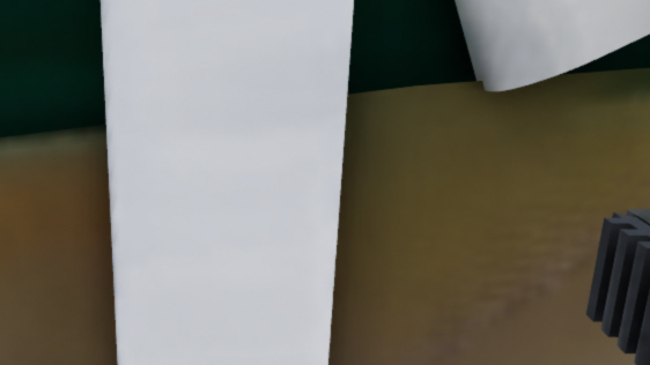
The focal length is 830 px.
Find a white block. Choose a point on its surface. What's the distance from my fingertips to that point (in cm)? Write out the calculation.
Where the fingertips would meet: pixel (219, 258), depth ≈ 9.7 cm
White block: pixel (219, 131), depth ≈ 15.7 cm
Ahead = object depth - fingertip depth = 15.7 - 9.7 = 6.0 cm
Right of the fingertips ≈ 0.0 cm
Down from the fingertips ≈ -2.4 cm
Straight-line distance = √(ahead² + right² + down²) = √(6.0² + 0.0² + (-2.4)²) = 6.5 cm
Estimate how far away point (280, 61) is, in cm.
15.2
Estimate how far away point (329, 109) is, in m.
0.16
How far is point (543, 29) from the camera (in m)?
0.15
